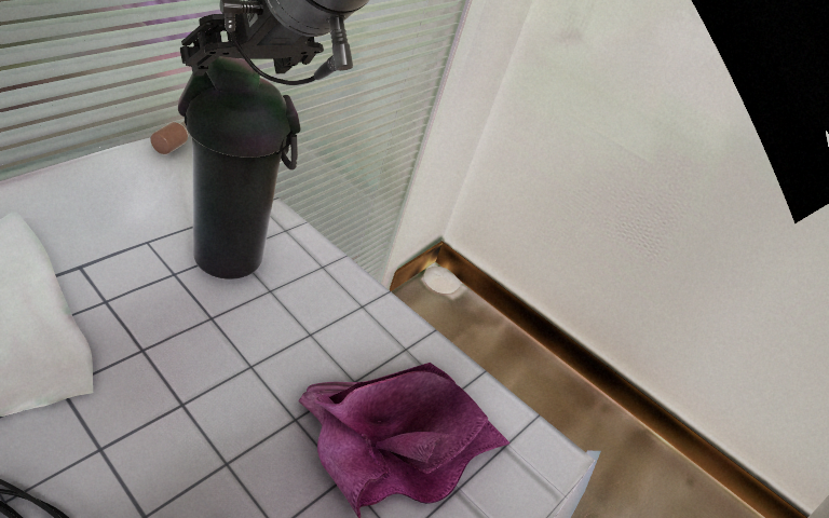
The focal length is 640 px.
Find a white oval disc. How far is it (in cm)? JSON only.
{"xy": [442, 285], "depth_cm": 183.9}
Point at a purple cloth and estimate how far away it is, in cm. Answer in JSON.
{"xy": [364, 453], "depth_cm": 53.2}
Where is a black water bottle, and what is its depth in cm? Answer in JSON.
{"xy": [221, 207], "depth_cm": 58.5}
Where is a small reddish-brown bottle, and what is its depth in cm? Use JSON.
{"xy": [166, 144], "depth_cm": 75.9}
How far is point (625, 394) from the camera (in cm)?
167.3
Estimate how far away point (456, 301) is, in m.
1.82
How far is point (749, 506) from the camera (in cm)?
156.5
